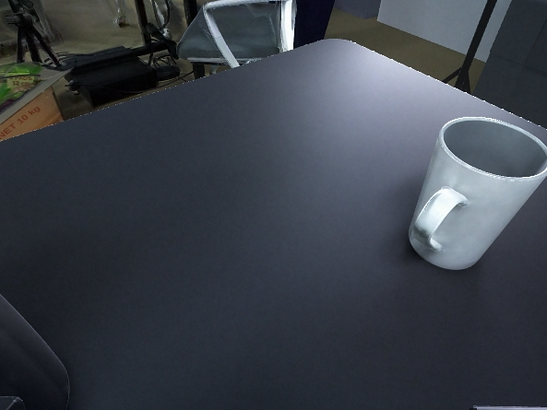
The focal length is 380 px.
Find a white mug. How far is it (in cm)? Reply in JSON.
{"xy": [456, 194], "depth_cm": 29.8}
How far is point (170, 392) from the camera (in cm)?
28.6
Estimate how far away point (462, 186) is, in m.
0.300
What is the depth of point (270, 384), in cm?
29.1
